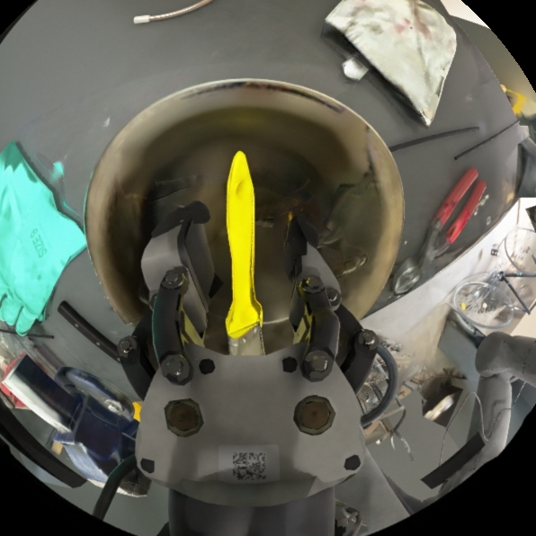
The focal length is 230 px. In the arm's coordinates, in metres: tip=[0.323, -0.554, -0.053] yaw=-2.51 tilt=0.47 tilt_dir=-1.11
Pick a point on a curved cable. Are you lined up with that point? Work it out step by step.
Curved cable: pixel (136, 19)
Where the gripper would land: (245, 219)
Error right in the image ~ -0.079 m
Error up in the image ~ 0.176 m
Image right, in the arm's axes = (cos(yaw), sin(yaw)) = (cos(-2.51), sin(-2.51)) = (-0.807, -0.590)
Image up, in the arm's axes = (-sin(yaw), cos(yaw)) = (0.590, -0.807)
Move = error right * image right + error up * image up = -0.079 * (-0.807, -0.590) + 0.176 * (0.590, -0.807) = (0.168, -0.095) m
New position = tip + move = (0.323, -0.554) + (0.168, -0.095) = (0.491, -0.649) m
Distance to move = sqrt(0.168**2 + (-0.095)**2) = 0.193 m
Lined up (within 0.02 m)? 0.193 >= 0.02, so no
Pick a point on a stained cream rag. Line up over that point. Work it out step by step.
Stained cream rag: pixel (372, 27)
Where the gripper would land: (245, 219)
Error right in the image ~ 0.100 m
Error up in the image ~ 0.152 m
Image right, in the arm's axes = (cos(yaw), sin(yaw)) = (cos(-2.51), sin(-2.51)) = (-0.807, -0.590)
Image up, in the arm's axes = (-sin(yaw), cos(yaw)) = (0.590, -0.807)
Move = error right * image right + error up * image up = 0.100 * (-0.807, -0.590) + 0.152 * (0.590, -0.807) = (0.009, -0.182) m
New position = tip + move = (0.323, -0.554) + (0.009, -0.182) = (0.332, -0.736) m
Distance to move = sqrt(0.009**2 + (-0.182)**2) = 0.182 m
Already lined up (within 0.02 m)? 0.182 >= 0.02, so no
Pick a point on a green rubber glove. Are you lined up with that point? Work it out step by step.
Green rubber glove: pixel (18, 245)
Where the gripper would land: (245, 219)
Error right in the image ~ -0.240 m
Error up in the image ~ -0.005 m
Image right, in the arm's axes = (cos(yaw), sin(yaw)) = (cos(-2.51), sin(-2.51)) = (-0.807, -0.590)
Image up, in the arm's axes = (-sin(yaw), cos(yaw)) = (0.590, -0.807)
Move = error right * image right + error up * image up = -0.240 * (-0.807, -0.590) + (-0.005) * (0.590, -0.807) = (0.191, 0.146) m
New position = tip + move = (0.323, -0.554) + (0.191, 0.146) = (0.514, -0.408) m
Distance to move = sqrt(0.191**2 + 0.146**2) = 0.240 m
Lined up (within 0.02 m)? 0.240 >= 0.02, so no
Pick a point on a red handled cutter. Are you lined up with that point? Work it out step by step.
Red handled cutter: pixel (429, 249)
Where the gripper would land: (245, 219)
Error right in the image ~ 0.196 m
Error up in the image ~ -0.043 m
Image right, in the arm's axes = (cos(yaw), sin(yaw)) = (cos(-2.51), sin(-2.51)) = (-0.807, -0.590)
Image up, in the arm's axes = (-sin(yaw), cos(yaw)) = (0.590, -0.807)
Move = error right * image right + error up * image up = 0.196 * (-0.807, -0.590) + (-0.043) * (0.590, -0.807) = (-0.184, -0.081) m
New position = tip + move = (0.323, -0.554) + (-0.184, -0.081) = (0.139, -0.635) m
Distance to move = sqrt((-0.184)**2 + (-0.081)**2) = 0.201 m
Lined up (within 0.02 m)? 0.201 >= 0.02, so no
